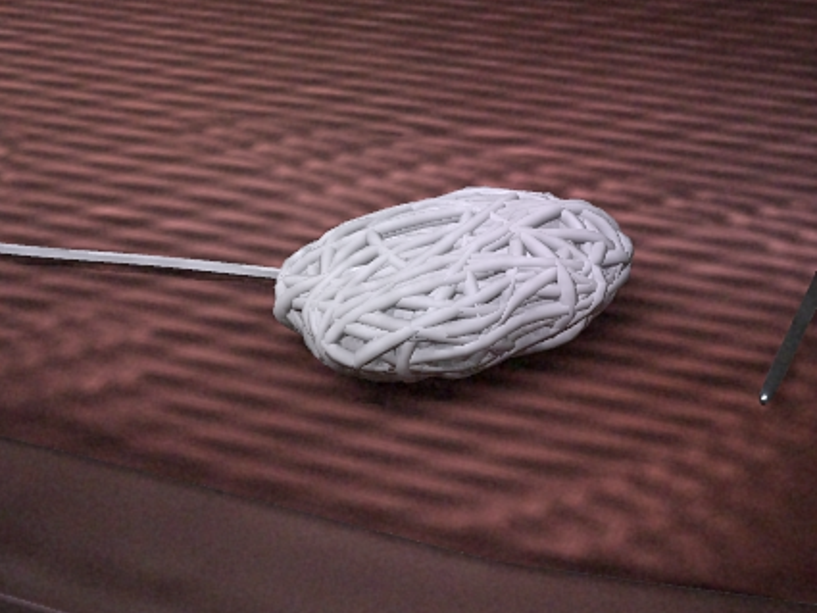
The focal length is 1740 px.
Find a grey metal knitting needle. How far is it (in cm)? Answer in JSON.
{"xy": [798, 331], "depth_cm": 25.6}
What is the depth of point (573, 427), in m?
0.246
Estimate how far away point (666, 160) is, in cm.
31.2
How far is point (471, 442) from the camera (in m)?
0.245
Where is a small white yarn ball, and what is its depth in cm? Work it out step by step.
Pixel: (543, 285)
Opposite edges: (290, 328), (630, 239)
Size in pixels = sqrt((630 - 290)^2 + (328 - 239)^2) = 351 px
True size ≈ 5.2 cm
Depth = focal length * true size / size in pixels = 1740 * 5.2 / 351 = 25.8 cm
